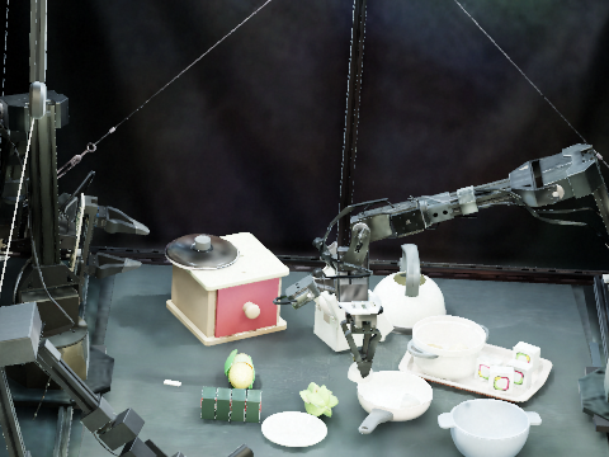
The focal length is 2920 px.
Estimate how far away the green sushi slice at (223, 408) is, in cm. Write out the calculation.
Actual span ~ 4.9 cm
Edges: (223, 388), (223, 420)
Span in pixels = 420 - 388 = 32 px
Distance = focal length * actual span / span in pixels = 2920 * 4.9 / 32 = 447.1 cm
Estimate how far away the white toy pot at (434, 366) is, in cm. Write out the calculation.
Actual span ~ 11.3 cm
Edges: (412, 332), (476, 358)
Span in pixels = sqrt((476 - 412)**2 + (358 - 332)**2) = 69 px
Distance = focal length * actual span / span in pixels = 2920 * 11.3 / 69 = 478.2 cm
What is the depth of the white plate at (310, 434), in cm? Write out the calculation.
Actual span ~ 10.1 cm
Edges: (261, 429), (327, 429)
Span in pixels = 327 - 261 = 66 px
Distance = focal length * actual span / span in pixels = 2920 * 10.1 / 66 = 446.8 cm
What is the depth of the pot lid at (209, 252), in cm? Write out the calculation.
Actual span ~ 12.1 cm
Edges: (165, 252), (239, 252)
Span in pixels = 239 - 165 = 74 px
Distance = focal length * actual span / span in pixels = 2920 * 12.1 / 74 = 477.5 cm
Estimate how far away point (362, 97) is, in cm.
483.0
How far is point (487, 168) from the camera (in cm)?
488.5
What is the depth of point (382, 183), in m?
4.901
